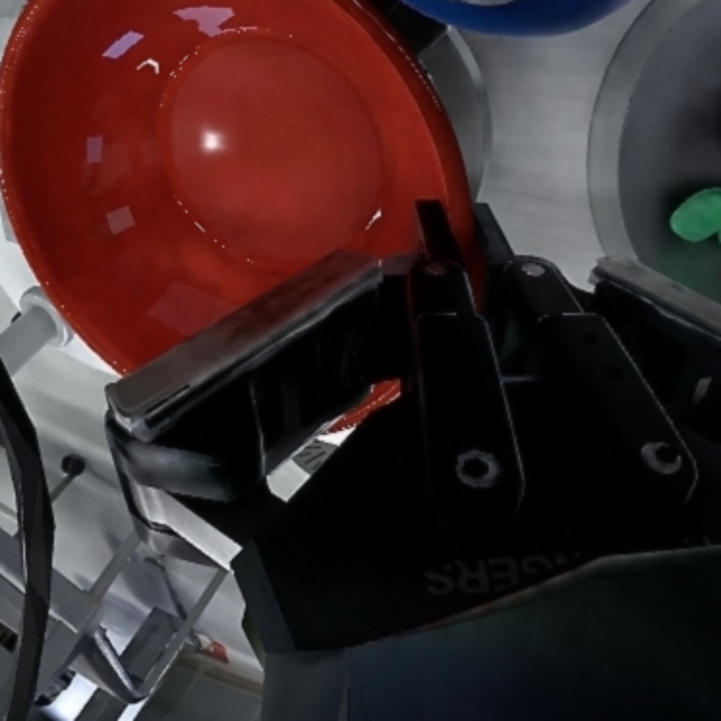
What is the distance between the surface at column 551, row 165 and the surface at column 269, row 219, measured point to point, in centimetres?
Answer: 10.3 cm
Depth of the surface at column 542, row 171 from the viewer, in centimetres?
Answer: 21.6 cm
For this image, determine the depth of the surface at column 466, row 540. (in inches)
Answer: 3.0 in
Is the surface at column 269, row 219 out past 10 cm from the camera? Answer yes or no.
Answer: Yes
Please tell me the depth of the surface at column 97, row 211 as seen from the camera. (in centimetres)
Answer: 21.8 cm
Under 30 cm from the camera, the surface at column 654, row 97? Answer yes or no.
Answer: Yes
